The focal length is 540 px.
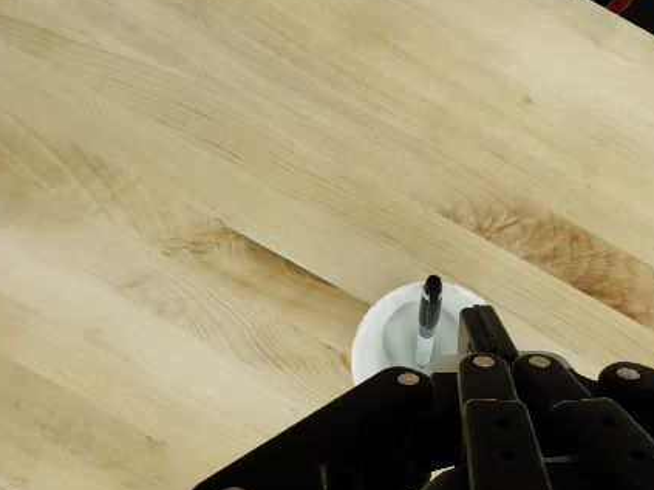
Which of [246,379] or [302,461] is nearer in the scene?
[302,461]

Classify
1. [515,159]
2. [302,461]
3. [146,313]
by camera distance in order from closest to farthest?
[302,461]
[515,159]
[146,313]

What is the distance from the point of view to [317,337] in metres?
0.410

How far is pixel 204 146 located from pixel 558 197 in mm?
271

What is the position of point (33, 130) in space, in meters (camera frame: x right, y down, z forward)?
(-0.222, -0.086, 0.442)

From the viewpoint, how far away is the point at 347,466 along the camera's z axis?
0.100m

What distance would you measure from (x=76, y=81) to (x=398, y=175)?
255 millimetres

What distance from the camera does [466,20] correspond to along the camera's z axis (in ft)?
1.337

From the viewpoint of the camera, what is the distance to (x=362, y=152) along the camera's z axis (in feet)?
1.352

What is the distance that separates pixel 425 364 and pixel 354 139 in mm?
175

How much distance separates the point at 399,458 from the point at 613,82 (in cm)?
38.0

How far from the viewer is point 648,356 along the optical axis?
38.1cm

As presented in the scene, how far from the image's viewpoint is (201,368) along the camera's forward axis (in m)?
0.419

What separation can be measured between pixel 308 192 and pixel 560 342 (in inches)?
8.73

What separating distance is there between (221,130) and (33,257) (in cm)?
17.4

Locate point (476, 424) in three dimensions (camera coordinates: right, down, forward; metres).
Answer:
(0.027, 0.032, 0.092)

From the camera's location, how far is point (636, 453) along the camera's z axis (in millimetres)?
83

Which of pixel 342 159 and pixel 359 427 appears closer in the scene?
pixel 359 427

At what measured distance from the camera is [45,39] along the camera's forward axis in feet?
1.455

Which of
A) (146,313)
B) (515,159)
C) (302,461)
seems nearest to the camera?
(302,461)

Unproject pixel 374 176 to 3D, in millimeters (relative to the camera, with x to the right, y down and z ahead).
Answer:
(37, -51, 410)

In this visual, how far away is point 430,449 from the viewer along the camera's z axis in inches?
4.54

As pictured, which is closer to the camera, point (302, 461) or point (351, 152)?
point (302, 461)
